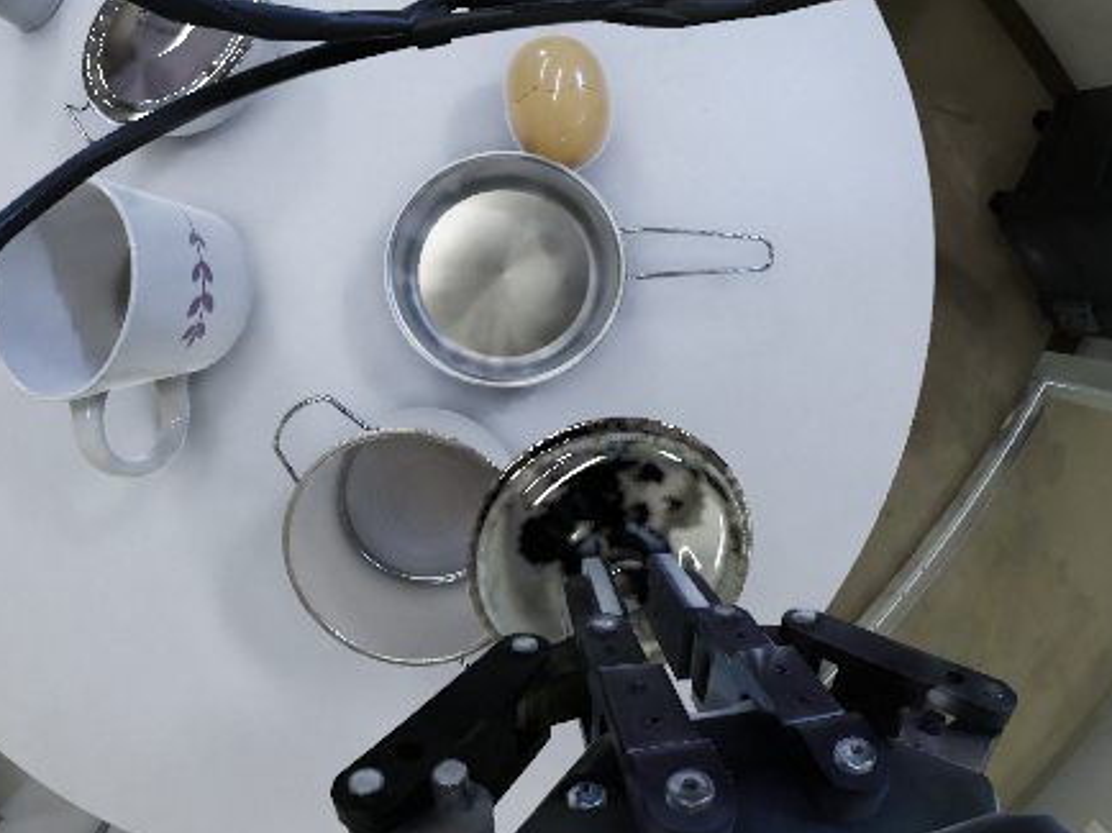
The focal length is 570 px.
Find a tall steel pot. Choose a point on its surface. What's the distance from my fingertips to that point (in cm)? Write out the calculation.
Where the fingertips would meet: pixel (623, 585), depth ≈ 16.6 cm
Tall steel pot: pixel (349, 539), depth ≈ 26.8 cm
Forward = object depth − fingertip depth = 26.8 − 16.6 = 10.2 cm
Right of the fingertips ≈ -11.5 cm
Down from the fingertips ≈ -0.1 cm
Total distance = √(forward² + right² + down²) = √(10.2² + (-11.5)² + (-0.1)²) = 15.4 cm
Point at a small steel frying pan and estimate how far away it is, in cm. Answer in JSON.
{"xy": [531, 296], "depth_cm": 24.5}
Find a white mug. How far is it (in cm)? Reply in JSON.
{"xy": [70, 342], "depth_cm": 18.8}
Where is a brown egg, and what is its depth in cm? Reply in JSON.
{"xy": [557, 55], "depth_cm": 17.8}
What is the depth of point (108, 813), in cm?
32.7
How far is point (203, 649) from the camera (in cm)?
28.5
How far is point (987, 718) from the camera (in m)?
0.074
